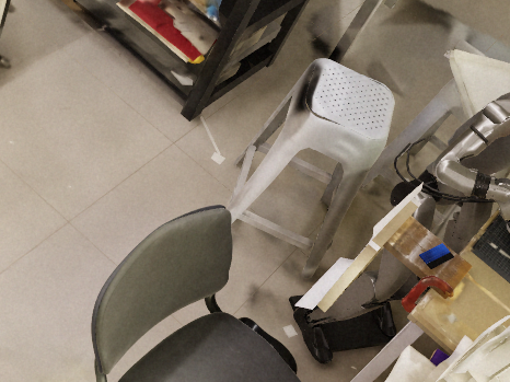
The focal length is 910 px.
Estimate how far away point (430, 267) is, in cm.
221.8
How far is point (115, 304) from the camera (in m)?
2.00
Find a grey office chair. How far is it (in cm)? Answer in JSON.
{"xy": [177, 269], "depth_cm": 219.6}
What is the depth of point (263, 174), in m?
2.95
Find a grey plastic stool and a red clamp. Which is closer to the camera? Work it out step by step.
Grey plastic stool: pixel (352, 123), depth ≈ 277.6 cm
Red clamp: pixel (408, 300), depth ≈ 223.4 cm
Compare the depths: 223.4 < 277.6
Closer: red clamp
